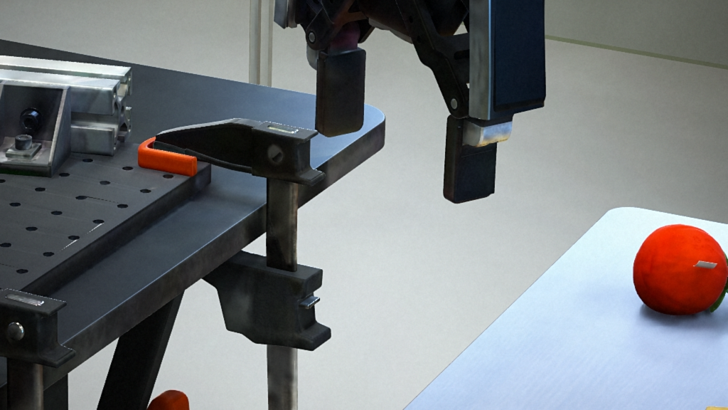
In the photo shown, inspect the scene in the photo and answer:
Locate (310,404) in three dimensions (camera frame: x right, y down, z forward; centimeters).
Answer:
(-6.0, 22.2, 296.3)

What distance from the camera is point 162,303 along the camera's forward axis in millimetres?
1349

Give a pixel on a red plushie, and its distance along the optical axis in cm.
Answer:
(664, 270), 145.6 cm

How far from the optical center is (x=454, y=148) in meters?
1.081

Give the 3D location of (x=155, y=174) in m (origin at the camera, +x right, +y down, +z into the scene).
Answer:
(-0.113, -0.017, 1.446)

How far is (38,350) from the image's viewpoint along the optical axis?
1195 millimetres

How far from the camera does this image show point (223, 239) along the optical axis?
1.400 metres

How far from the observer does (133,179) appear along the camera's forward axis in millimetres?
1437

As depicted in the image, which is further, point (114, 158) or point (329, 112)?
point (114, 158)

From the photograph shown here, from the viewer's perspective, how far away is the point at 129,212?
1392 mm

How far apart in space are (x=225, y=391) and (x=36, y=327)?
1804 millimetres

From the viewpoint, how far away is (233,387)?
2997mm

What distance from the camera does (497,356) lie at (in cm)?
142.1

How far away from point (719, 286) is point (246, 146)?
27.2 centimetres

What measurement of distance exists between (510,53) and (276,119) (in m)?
0.529

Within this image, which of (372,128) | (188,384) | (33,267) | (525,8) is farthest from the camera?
(188,384)

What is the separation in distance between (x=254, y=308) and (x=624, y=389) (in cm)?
21.0

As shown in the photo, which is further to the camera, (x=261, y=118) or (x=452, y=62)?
(x=261, y=118)
